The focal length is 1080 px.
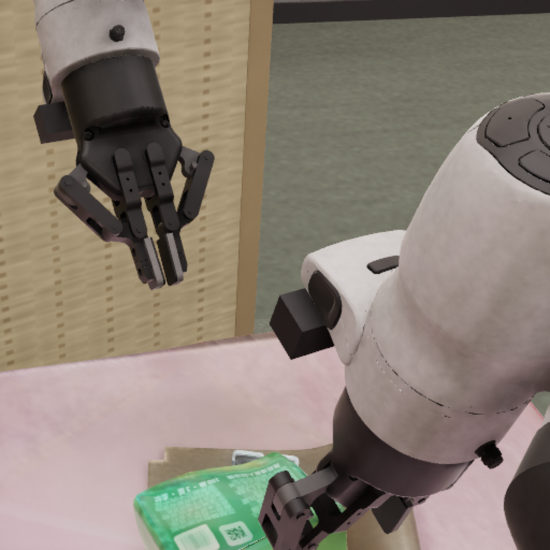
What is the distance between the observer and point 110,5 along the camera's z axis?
0.813m

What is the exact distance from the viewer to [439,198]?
43.4 centimetres

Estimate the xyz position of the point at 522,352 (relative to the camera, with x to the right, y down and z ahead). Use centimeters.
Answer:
(10.2, 3.2, 44.6)

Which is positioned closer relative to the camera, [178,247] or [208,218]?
[178,247]

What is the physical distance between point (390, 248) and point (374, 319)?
0.075 meters

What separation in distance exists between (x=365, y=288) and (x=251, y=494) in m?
0.314

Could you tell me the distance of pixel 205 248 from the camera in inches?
59.75

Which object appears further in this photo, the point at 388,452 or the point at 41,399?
the point at 41,399

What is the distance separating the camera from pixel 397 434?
506mm

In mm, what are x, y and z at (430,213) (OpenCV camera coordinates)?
(63, -25, 441)

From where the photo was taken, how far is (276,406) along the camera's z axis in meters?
1.019

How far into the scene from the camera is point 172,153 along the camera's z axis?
2.764 ft

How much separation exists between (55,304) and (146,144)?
0.618m

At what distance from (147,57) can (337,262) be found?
14.21 inches

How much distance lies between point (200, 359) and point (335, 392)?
0.140m

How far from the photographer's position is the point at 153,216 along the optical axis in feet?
2.775

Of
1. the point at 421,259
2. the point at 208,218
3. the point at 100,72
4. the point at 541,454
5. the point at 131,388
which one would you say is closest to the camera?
the point at 541,454

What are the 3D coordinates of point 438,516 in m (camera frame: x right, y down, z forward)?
(0.138, 0.203, 0.910)

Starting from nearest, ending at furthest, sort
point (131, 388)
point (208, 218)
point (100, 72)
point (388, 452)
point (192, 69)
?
point (388, 452), point (100, 72), point (131, 388), point (192, 69), point (208, 218)

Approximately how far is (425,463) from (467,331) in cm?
10.9

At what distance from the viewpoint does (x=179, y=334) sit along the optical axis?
1569mm

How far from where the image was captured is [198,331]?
158.8cm

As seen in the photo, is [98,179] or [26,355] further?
[26,355]
